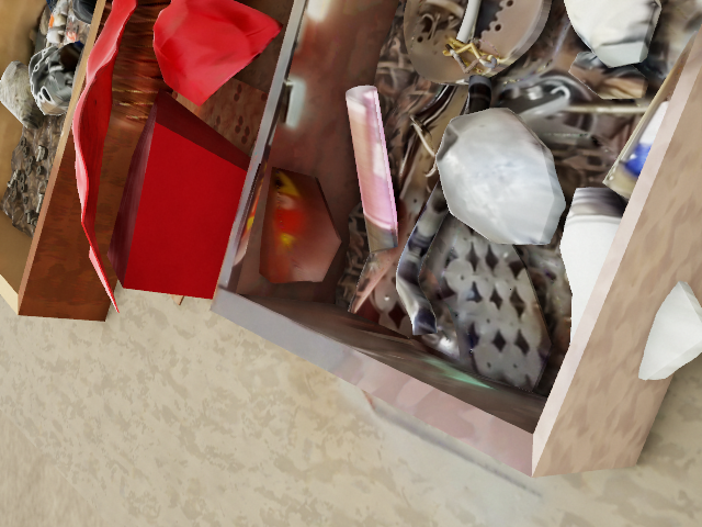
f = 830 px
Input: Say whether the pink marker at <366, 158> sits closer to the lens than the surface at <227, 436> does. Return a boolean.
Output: True
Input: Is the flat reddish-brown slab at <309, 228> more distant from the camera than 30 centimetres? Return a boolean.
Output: True
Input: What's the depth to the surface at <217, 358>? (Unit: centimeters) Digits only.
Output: 77.6
